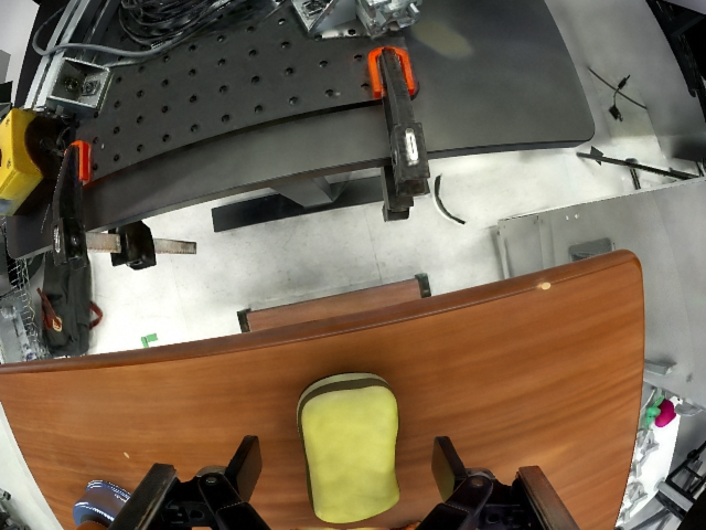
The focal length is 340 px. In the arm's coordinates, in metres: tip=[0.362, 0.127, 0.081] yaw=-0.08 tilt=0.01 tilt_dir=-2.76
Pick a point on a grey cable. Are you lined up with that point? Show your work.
Grey cable: at (185, 33)
Going straight down, the gripper lands at: (347, 418)
Offset right in the image ≈ -0.133 m
Offset up in the image ≈ 0.278 m
Image right, in the arm's axes = (cos(yaw), sin(yaw)) = (cos(-0.08), sin(-0.08)) = (0.997, -0.080)
Image up, in the arm's axes = (-sin(yaw), cos(yaw)) = (0.080, 0.997)
Move = offset right × image right + offset up × image up = -0.133 × (0.997, -0.080) + 0.278 × (0.080, 0.997) = (-0.110, 0.288) m
New position = tip + move = (0.362, 0.127) + (-0.110, 0.288) = (0.252, 0.415) m
Distance to move = √((-0.110)² + 0.288²) = 0.308 m
Lined up (within 0.02 m)? 0.308 ≥ 0.02, so no
